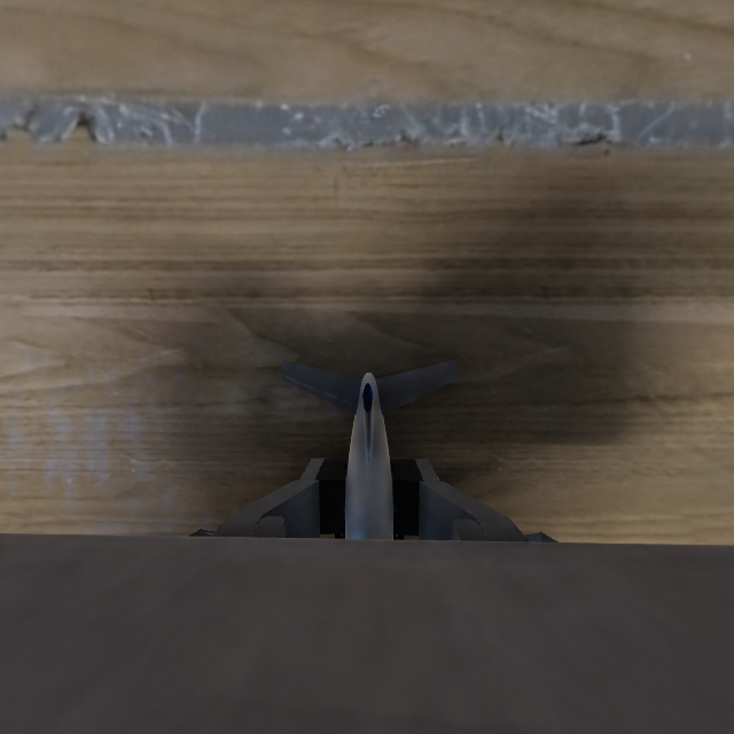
Input: Need depth of the toy plane at (361, 507) from the camera. Use centimetres. Number only.
Output: 6.3
Input: Need depth of pixel (281, 118) from the camera. Use centimetres. Number only.
Output: 9.8
Input: Need depth of pixel (221, 262) from the camera. Use centimetres. Number only.
Output: 10.3
Input: Need depth of pixel (421, 127) from the camera. Use centimetres. Number only.
Output: 9.8
Input: Need depth of pixel (22, 82) from the camera. Use centimetres. Number only.
Output: 9.7
Input: Need depth of pixel (593, 414) from the camera. Use centimetres. Number only.
Output: 11.0
Input: Range to pixel (226, 413)? Use centimetres. Number only.
Output: 11.0
Input: Compute the depth of pixel (571, 224) in camera coordinates. Use centimetres. Number only.
Output: 10.2
